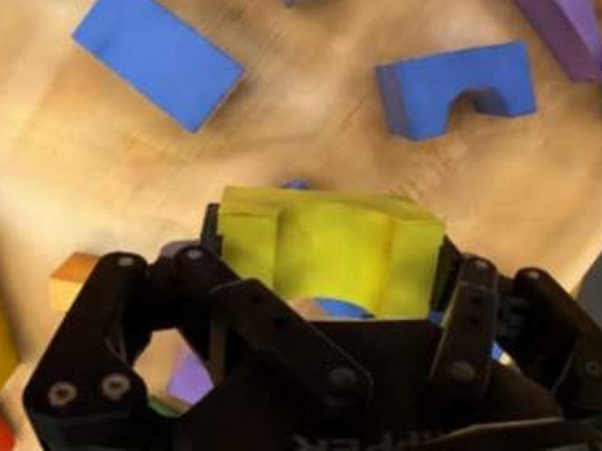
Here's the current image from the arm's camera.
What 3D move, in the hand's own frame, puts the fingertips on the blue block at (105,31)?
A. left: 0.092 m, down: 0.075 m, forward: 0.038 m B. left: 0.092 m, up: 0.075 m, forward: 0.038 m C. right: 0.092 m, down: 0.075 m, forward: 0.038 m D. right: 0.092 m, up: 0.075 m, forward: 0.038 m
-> B
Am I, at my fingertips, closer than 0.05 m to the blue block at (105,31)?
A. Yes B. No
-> B
